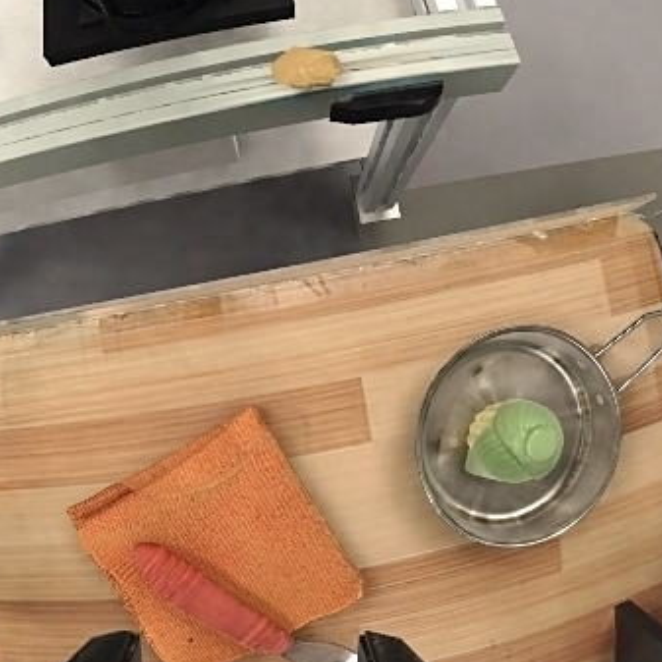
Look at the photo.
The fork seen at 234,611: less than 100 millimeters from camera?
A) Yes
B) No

B)

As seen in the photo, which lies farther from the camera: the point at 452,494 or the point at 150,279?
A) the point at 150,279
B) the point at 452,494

A)

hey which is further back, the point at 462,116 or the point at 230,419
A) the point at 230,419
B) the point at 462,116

B)

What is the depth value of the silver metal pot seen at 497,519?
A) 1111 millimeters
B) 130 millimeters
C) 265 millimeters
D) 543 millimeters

C)

